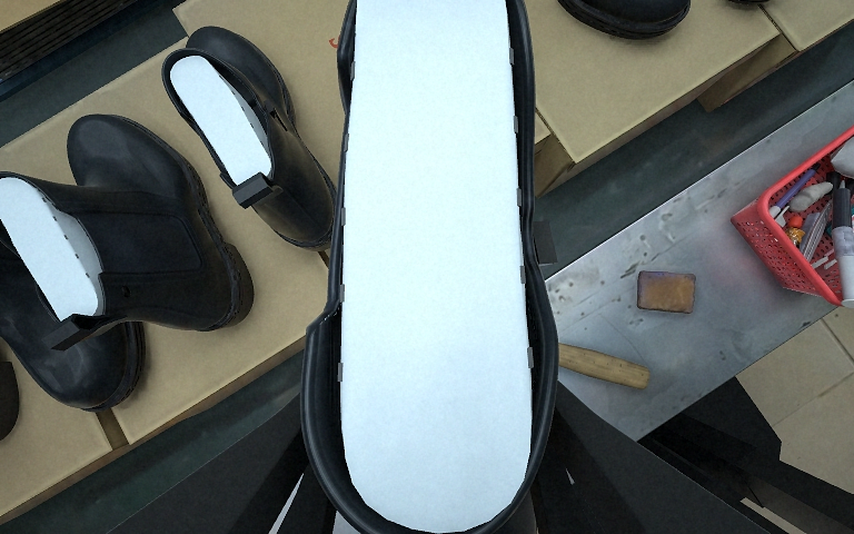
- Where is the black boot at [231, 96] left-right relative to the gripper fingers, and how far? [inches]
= left by 4.8
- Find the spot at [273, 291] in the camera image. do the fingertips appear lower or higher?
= lower
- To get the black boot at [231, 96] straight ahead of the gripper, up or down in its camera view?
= up
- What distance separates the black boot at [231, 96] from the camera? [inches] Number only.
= 8.9
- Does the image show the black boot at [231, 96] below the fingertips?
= no
